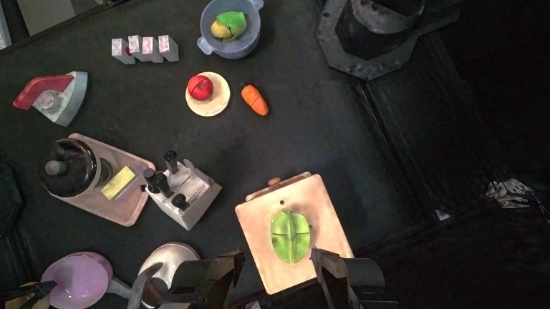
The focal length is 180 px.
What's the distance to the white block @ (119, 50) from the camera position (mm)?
approx. 390 mm
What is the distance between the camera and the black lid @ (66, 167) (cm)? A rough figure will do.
approx. 34 cm
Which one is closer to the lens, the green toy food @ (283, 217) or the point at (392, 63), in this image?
the green toy food @ (283, 217)
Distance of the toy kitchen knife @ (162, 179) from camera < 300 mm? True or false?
true
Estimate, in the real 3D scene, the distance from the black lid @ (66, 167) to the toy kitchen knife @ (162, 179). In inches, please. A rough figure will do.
approx. 10 in
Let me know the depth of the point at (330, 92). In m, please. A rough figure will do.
approx. 0.41 m
